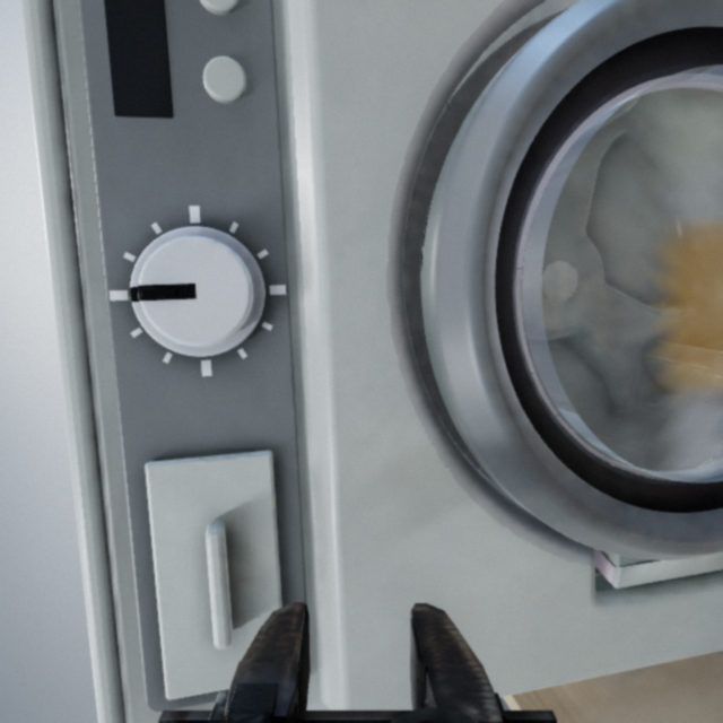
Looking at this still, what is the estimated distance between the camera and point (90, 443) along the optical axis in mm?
201

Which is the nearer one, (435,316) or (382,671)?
(435,316)

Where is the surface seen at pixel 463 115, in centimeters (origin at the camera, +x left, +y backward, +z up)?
(-4.6, -23.2, 11.0)

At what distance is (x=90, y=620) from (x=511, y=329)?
205 mm

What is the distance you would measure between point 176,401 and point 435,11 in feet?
0.59

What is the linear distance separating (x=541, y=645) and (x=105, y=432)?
0.691ft

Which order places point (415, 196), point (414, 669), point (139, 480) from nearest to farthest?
point (414, 669)
point (139, 480)
point (415, 196)

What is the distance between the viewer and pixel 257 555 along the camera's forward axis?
0.700 ft

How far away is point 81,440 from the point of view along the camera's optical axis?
199 millimetres

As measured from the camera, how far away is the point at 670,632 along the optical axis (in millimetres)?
249

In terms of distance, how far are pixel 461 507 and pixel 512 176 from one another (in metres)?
0.13

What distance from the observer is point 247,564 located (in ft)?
0.70

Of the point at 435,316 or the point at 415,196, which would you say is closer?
the point at 435,316

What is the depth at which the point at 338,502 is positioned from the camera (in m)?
0.21

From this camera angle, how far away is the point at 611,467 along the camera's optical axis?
22.7 centimetres

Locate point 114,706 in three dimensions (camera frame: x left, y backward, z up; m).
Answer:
(0.101, -0.213, -0.142)

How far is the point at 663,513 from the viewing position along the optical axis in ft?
0.73
